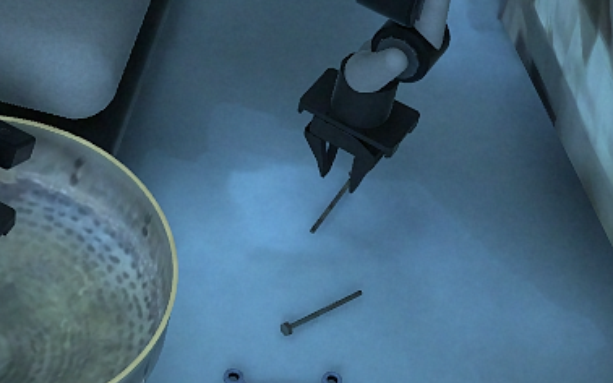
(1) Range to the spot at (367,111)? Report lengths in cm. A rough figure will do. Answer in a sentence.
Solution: The depth is 150 centimeters.
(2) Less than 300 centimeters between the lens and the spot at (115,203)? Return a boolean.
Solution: True
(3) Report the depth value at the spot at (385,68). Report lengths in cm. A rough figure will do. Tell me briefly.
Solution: Maybe 143 centimeters.
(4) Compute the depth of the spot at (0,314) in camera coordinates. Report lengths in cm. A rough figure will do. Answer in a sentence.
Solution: It's roughly 146 centimeters from the lens.
